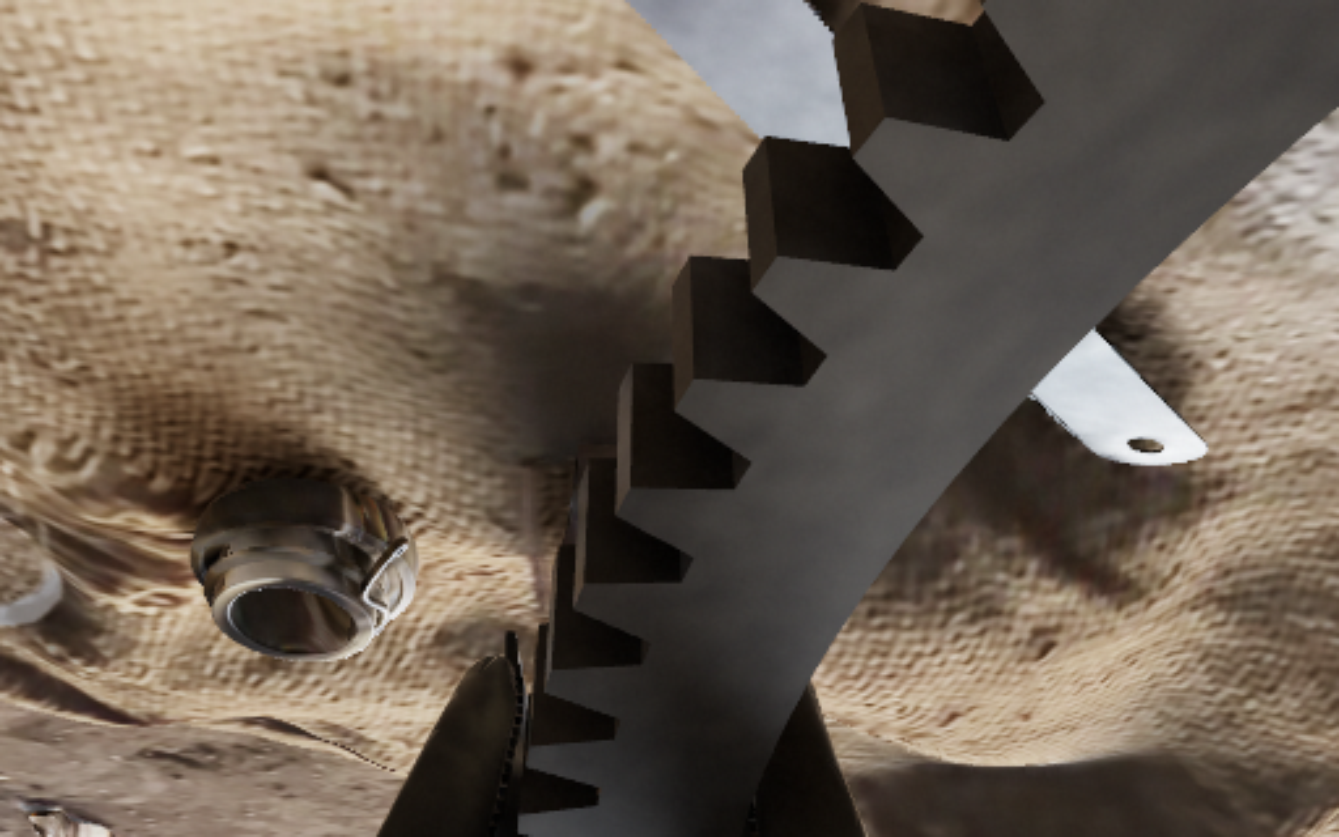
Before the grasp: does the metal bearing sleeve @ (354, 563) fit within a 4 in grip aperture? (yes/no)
yes
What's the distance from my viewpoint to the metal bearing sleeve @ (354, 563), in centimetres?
about 34.4 cm
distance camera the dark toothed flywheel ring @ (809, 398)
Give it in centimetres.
about 6.5 cm
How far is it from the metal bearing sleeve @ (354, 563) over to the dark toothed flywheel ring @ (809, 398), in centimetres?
about 29.3 cm
